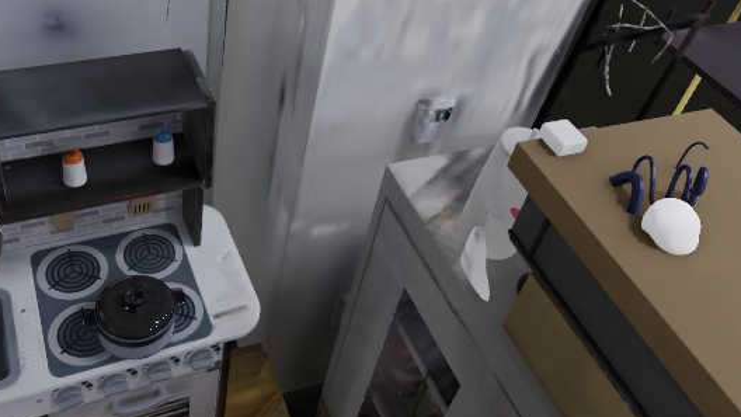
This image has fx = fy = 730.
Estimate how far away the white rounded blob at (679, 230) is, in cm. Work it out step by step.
Actual size ≈ 6.4 cm
Edge pixels: (652, 203), (695, 246)
Apparent size = sqrt((695 - 652)^2 + (246 - 203)^2) = 61 px
Depth = focal length * actual size / apparent size = 730 * 6.4 / 61 = 76.6 cm
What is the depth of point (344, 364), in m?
1.573
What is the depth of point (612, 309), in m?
0.813
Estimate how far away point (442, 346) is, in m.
1.155
